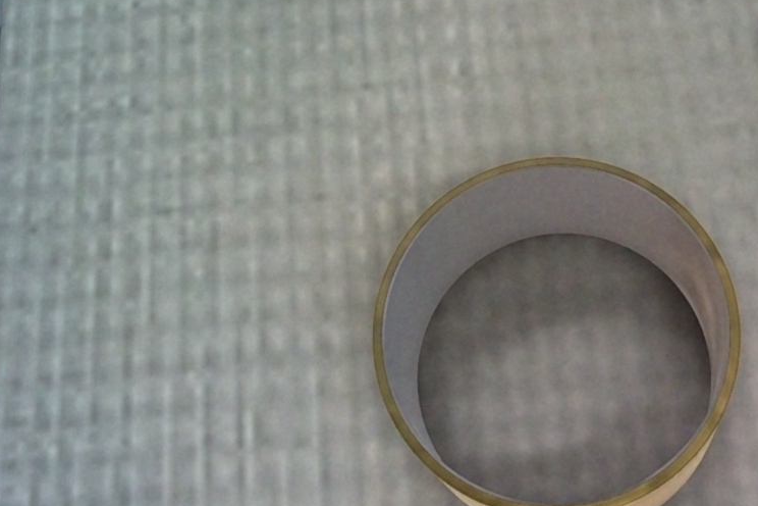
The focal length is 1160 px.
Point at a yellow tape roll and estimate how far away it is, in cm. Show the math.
Pixel: (675, 238)
Edge pixels: (427, 209), (691, 473)
Span in pixels = √((691 - 427)² + (473 - 209)²) = 373 px
Actual span ≈ 8.7 cm
Distance from the camera = focal length · actual span / span in pixels = 1160 · 8.7 / 373 = 27.1 cm
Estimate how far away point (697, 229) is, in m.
0.28
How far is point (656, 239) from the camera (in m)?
0.31
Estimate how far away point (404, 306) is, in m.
0.29
